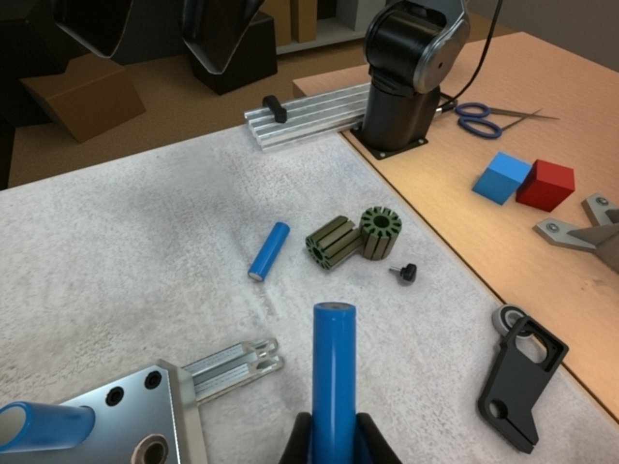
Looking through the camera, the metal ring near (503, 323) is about 25 centimetres away.
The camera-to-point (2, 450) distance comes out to 11 centimetres.
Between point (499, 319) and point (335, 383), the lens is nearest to point (335, 383).
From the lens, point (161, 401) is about 16 centimetres away.
